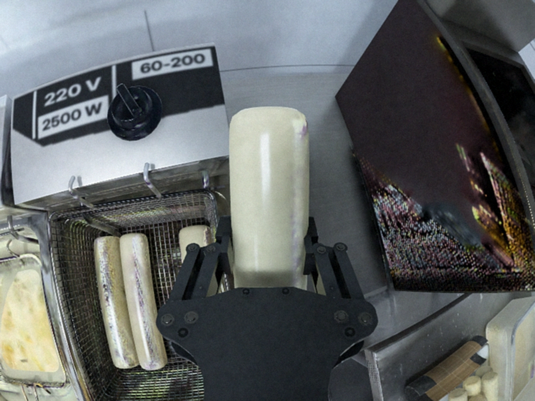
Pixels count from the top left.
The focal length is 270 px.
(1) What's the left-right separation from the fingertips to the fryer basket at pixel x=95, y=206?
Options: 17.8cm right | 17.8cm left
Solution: 17.8cm left
